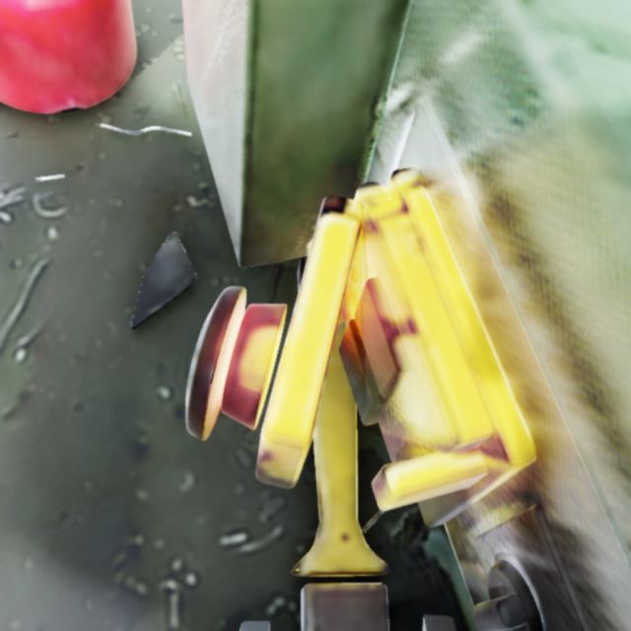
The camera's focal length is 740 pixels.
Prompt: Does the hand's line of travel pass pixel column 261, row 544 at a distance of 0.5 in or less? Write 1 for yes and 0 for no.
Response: 0

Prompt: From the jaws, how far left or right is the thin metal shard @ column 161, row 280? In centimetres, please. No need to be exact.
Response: left by 6

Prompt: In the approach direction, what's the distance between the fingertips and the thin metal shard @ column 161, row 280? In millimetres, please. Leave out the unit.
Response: 89

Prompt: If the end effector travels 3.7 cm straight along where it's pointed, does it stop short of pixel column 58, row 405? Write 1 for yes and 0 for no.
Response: 1

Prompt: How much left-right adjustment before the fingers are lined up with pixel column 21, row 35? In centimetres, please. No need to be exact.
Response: left by 11

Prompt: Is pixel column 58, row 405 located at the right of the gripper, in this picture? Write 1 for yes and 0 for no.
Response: 0

